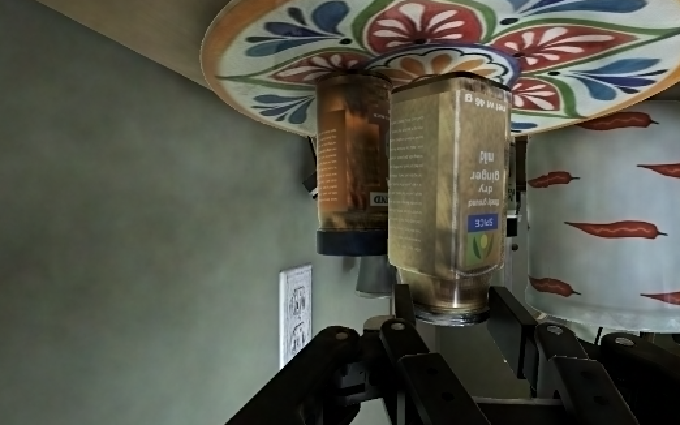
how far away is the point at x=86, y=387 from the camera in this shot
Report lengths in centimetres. Around 18.3cm
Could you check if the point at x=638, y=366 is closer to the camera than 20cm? Yes
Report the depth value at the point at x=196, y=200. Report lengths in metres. Around 0.253m
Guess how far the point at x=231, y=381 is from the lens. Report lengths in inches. Around 11.2in
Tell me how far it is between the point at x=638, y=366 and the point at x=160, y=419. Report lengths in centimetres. Around 24.6cm
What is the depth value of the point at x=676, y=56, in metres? Around 0.153m
